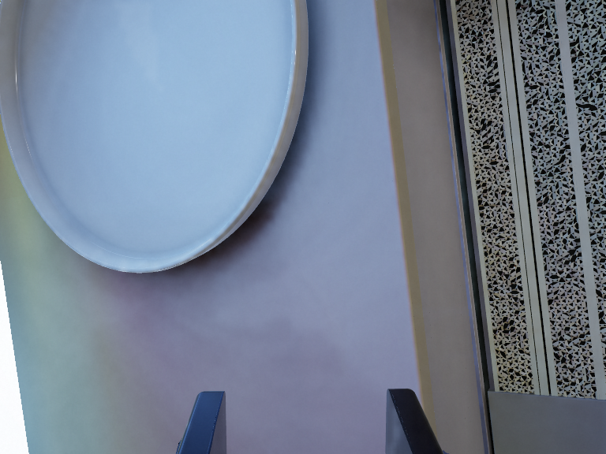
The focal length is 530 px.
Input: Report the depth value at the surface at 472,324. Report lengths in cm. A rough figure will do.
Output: 42 centimeters
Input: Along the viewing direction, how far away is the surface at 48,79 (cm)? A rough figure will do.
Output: 38 centimeters
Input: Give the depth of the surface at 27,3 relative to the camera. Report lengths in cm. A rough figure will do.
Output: 39 centimeters
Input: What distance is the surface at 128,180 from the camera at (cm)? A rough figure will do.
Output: 35 centimeters
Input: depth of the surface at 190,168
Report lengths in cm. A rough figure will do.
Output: 32 centimeters
